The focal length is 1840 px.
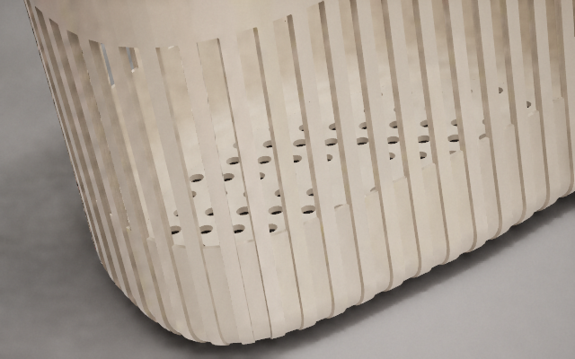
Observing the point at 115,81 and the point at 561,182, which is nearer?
the point at 115,81

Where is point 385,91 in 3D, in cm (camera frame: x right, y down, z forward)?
(2.8, -2.5, 51.9)

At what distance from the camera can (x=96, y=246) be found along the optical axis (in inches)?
17.64

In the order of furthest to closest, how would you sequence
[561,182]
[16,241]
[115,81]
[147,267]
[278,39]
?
[278,39]
[16,241]
[561,182]
[147,267]
[115,81]

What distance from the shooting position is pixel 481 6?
1.353ft

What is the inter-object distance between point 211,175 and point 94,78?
0.032 m

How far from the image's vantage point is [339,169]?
1.593ft

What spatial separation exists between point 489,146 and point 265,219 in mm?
61

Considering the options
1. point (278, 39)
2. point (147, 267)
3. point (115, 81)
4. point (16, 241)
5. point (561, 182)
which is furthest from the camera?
point (278, 39)

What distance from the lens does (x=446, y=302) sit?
1.417 ft

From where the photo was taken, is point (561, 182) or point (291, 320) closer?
point (291, 320)

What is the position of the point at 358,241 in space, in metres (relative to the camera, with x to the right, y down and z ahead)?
(0.016, 0.014, 0.418)

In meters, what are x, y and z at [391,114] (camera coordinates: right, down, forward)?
(0.029, -0.018, 0.507)

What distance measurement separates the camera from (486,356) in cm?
41.2

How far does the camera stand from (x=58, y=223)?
48.9 cm

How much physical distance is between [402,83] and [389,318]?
0.058 metres

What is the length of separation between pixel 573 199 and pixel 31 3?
147 mm

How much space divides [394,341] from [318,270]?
0.97 inches

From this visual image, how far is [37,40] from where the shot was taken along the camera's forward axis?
420 mm

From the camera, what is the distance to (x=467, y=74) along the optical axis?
417mm

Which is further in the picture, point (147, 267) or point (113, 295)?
point (113, 295)

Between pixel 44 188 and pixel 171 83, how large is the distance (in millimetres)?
46

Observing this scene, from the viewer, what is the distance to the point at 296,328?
0.425 m
